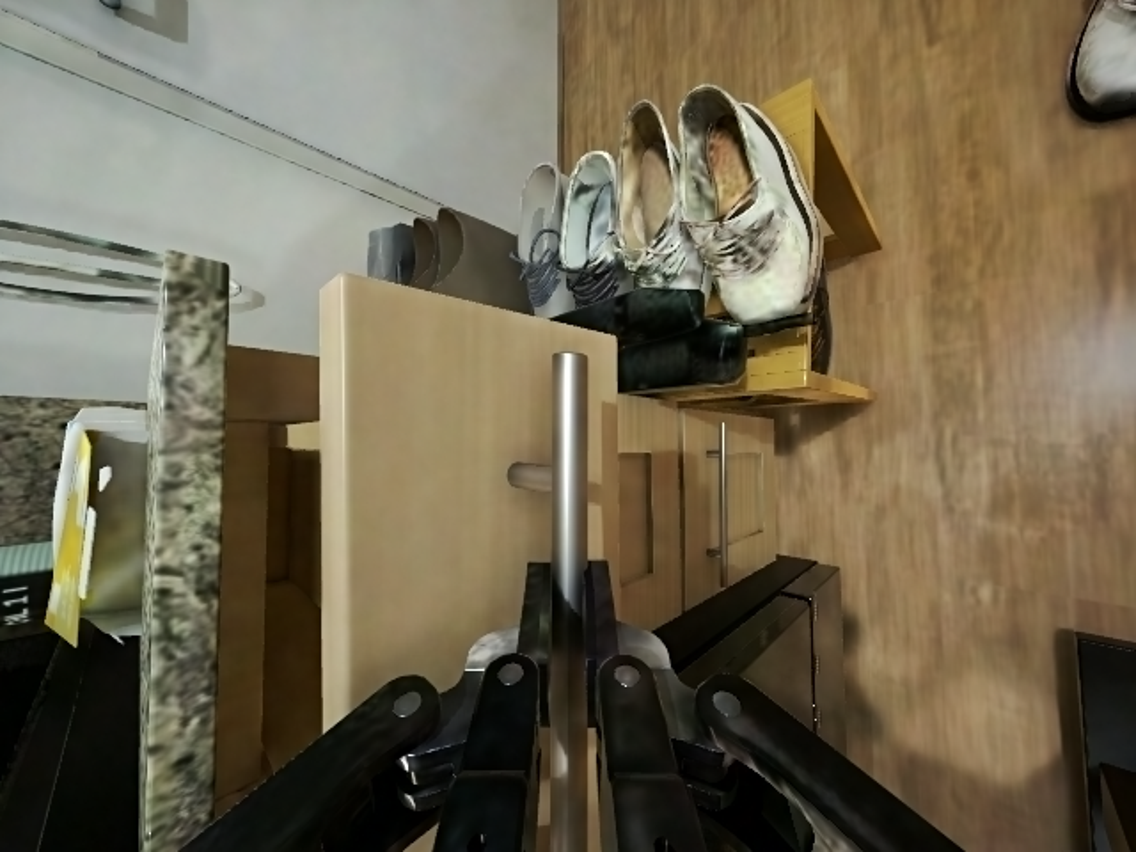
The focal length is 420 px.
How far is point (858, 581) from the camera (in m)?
0.71
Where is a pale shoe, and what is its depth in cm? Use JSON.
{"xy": [735, 213], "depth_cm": 35.7}
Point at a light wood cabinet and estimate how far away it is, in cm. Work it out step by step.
Pixel: (716, 441)
Edges: (726, 414), (726, 587)
Size in pixels = 587 - 414 = 173 px
Actual size ~ 22.5 cm
Distance = focal length * actual size / size in pixels = 420 * 22.5 / 173 = 54.6 cm
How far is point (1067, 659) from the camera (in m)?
0.55
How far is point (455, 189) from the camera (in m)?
0.99
